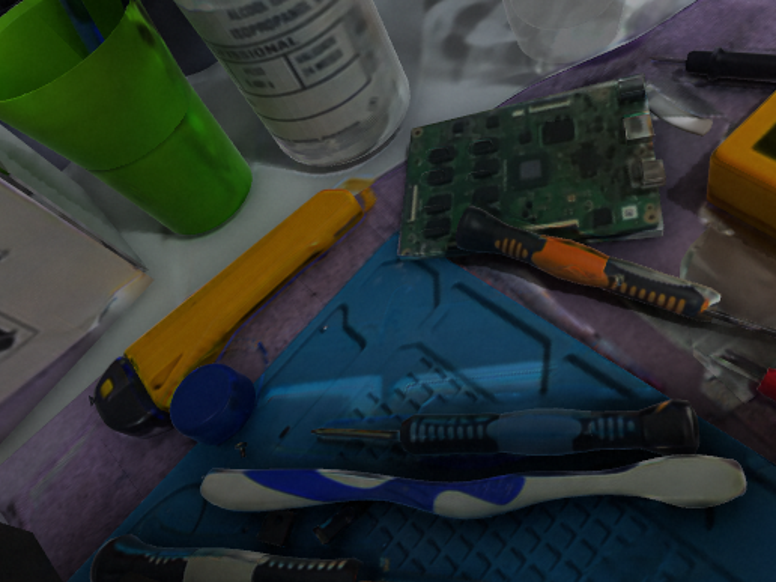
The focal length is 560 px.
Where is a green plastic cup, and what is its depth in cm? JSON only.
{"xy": [98, 110], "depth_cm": 21.9}
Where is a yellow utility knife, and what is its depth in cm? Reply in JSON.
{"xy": [214, 310], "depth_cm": 24.2}
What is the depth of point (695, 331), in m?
0.201
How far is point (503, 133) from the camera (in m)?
0.262
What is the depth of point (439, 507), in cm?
18.1
